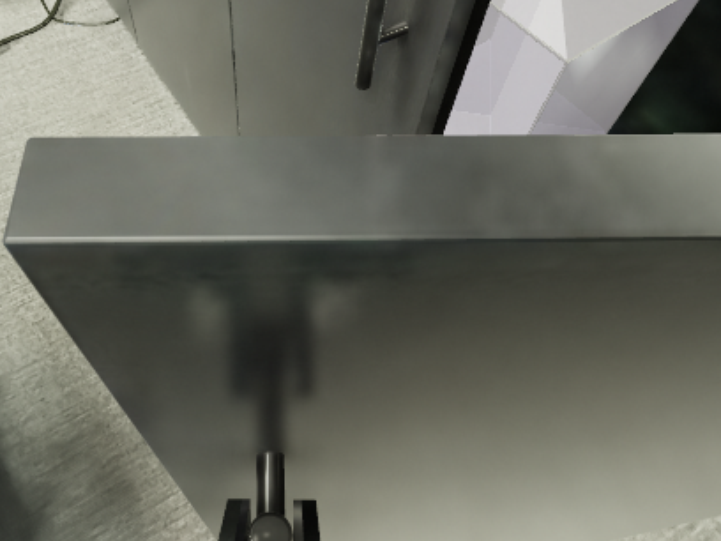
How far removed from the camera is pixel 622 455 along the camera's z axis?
23.2 cm

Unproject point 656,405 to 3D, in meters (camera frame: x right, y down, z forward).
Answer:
(0.079, 0.037, 0.177)

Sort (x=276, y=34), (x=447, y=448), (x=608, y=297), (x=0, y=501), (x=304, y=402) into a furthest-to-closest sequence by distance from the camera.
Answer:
(x=0, y=501) > (x=276, y=34) > (x=447, y=448) > (x=304, y=402) > (x=608, y=297)

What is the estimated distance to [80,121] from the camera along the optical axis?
3.718ft

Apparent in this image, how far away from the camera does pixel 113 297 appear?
9.9 cm

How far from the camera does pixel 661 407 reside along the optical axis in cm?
17.9

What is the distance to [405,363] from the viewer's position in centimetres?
13.6

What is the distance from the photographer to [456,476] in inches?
9.89

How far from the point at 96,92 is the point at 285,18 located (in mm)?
764

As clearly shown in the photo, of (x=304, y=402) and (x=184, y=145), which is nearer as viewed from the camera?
(x=184, y=145)

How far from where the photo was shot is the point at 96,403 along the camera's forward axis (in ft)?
2.877

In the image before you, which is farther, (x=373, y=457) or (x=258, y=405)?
(x=373, y=457)

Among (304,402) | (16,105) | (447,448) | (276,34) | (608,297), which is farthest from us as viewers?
(16,105)

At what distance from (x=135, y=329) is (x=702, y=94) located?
65.7cm

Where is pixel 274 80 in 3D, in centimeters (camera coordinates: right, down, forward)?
(-9.3, -20.5, 65.7)

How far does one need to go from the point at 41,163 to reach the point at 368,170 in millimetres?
51

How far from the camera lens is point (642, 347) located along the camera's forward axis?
13.7 cm

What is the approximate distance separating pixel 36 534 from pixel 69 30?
100.2 centimetres

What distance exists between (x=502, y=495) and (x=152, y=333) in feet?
0.764

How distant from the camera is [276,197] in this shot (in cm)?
9.2

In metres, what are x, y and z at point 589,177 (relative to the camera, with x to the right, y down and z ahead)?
(0.035, -0.015, 0.101)

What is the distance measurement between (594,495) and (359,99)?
35.1 centimetres

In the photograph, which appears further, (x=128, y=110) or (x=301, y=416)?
(x=128, y=110)
